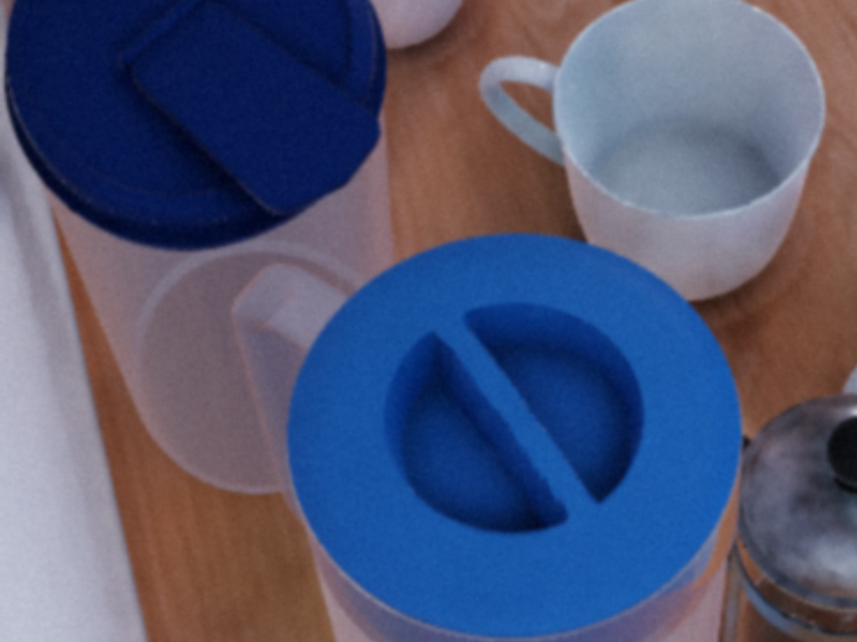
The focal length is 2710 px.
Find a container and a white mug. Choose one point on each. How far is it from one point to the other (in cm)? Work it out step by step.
Container: pixel (470, 543), depth ≈ 75.4 cm
White mug: pixel (691, 114), depth ≈ 109.7 cm
Offset in the image plane ≈ 17.8 cm
Depth offset = 109.7 - 75.4 = 34.3 cm
Total distance = √(offset in the image plane² + depth offset²) = √(17.8² + 34.3²) = 38.6 cm
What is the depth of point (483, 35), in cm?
112.7
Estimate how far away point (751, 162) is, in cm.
109.8
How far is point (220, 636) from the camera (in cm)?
100.5
